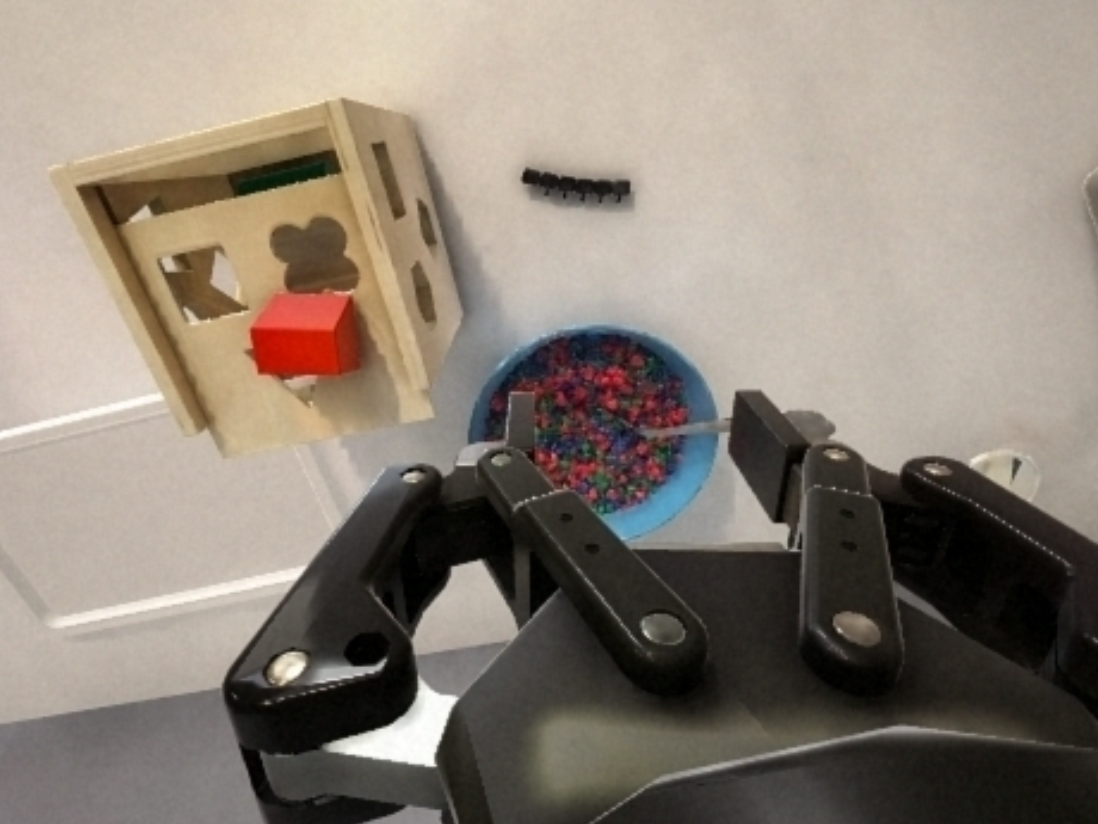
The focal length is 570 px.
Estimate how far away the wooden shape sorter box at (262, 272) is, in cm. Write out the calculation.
Physical size ≈ 16.4 cm
Edges: (226, 124), (304, 444)
Size in the image = √((304 − 226)² + (444 − 124)²) = 329 px
Distance from the camera = focal length × physical size ÷ size in the image = 570 × 16.4 ÷ 329 = 28.4 cm
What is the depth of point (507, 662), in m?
0.077
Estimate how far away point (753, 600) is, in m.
0.087
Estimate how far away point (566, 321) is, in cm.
43.0
